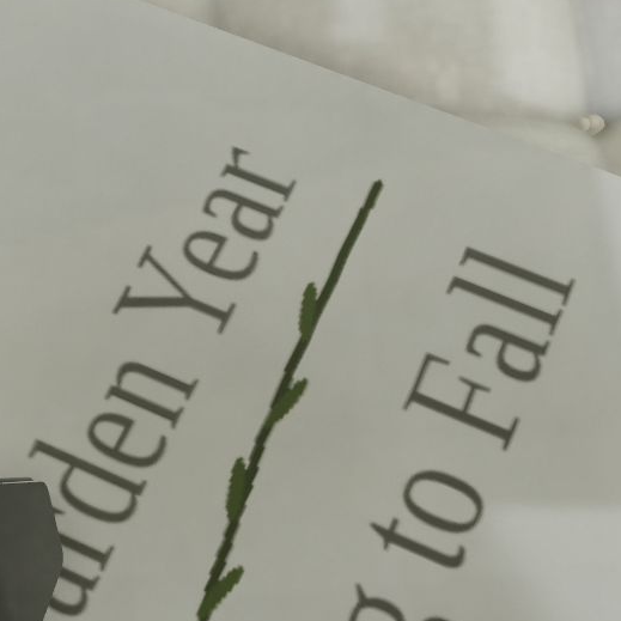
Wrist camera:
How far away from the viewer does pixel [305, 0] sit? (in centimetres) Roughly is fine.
22cm
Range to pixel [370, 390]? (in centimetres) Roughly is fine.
17cm
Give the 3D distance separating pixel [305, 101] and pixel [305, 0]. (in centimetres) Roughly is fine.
5cm
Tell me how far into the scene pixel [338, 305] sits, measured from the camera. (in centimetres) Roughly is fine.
17cm
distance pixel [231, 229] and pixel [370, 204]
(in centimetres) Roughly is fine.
2cm
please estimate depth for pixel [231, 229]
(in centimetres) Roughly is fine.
18cm
